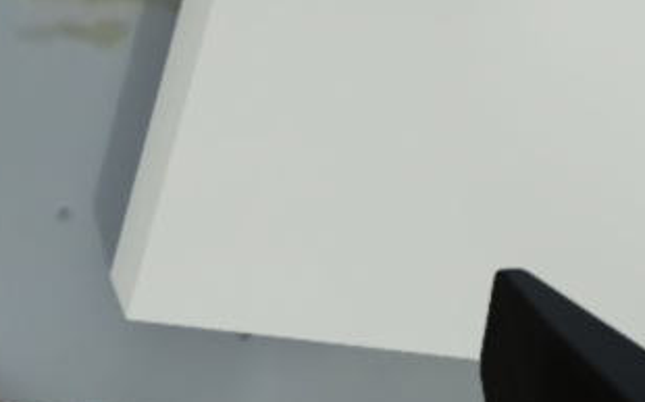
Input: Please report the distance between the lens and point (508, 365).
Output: 0.111 metres
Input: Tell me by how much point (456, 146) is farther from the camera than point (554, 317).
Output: 0.100 metres
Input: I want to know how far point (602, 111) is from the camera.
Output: 0.208 metres
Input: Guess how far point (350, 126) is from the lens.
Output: 0.191 metres
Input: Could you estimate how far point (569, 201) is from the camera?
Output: 0.213 metres
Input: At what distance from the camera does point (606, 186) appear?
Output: 0.215 metres
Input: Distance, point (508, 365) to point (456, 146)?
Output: 0.093 metres
